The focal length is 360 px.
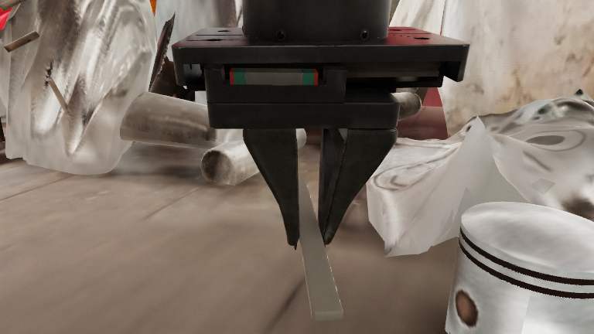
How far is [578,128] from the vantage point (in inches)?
12.67

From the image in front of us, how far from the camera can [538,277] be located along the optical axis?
5.50 inches

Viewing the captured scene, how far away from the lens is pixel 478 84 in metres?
0.523

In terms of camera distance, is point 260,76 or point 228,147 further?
point 228,147

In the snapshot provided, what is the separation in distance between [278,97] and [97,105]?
0.372 m

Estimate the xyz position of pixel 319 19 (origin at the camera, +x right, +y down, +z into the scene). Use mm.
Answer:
(7, -48, 117)

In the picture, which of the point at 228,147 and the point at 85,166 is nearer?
the point at 228,147

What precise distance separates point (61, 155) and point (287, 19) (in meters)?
0.460

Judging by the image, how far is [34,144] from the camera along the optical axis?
0.483 metres

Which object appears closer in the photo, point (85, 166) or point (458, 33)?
point (85, 166)

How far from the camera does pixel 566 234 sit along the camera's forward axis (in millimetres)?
151

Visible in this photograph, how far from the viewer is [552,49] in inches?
19.20

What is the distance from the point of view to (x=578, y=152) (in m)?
0.287

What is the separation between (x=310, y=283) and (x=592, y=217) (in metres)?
0.222

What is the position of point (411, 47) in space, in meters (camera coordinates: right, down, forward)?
(0.038, -0.039, 0.119)

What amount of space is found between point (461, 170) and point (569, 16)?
1.241 ft

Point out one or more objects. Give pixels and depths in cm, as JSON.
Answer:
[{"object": "thin grey bar", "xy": [317, 279], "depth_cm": 14.2}]

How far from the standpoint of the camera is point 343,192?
15.4 cm
